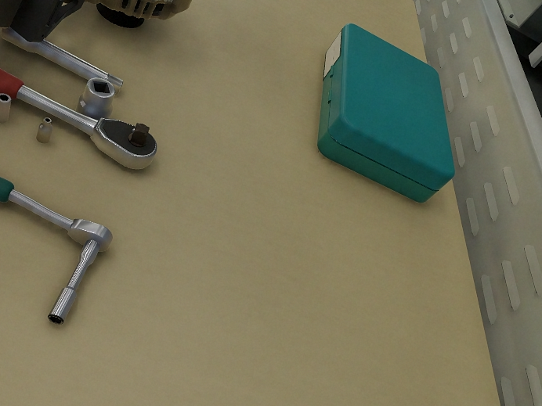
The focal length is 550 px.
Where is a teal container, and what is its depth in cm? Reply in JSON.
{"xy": [393, 131], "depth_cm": 64.9}
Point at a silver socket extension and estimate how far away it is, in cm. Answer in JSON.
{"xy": [84, 256], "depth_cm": 42.3}
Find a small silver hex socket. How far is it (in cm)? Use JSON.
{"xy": [5, 102], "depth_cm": 46.8}
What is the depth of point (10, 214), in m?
0.435
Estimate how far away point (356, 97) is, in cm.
66.0
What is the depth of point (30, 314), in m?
0.394
